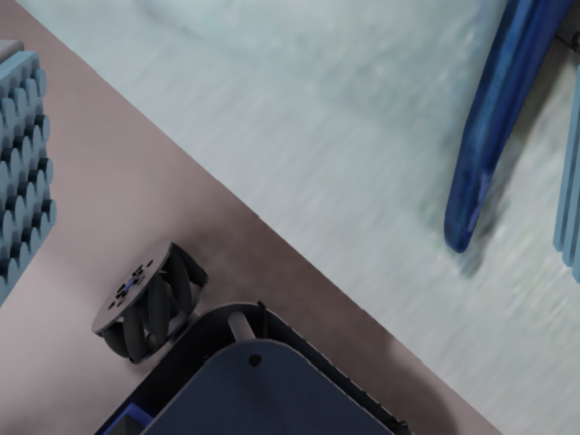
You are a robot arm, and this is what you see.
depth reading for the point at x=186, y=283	101.1 cm
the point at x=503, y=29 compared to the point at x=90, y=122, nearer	the point at x=503, y=29
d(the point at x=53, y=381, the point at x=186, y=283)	26.3 cm
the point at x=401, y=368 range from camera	123.5 cm
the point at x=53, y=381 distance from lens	114.5 cm
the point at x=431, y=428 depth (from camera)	126.2 cm
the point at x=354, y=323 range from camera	121.0 cm
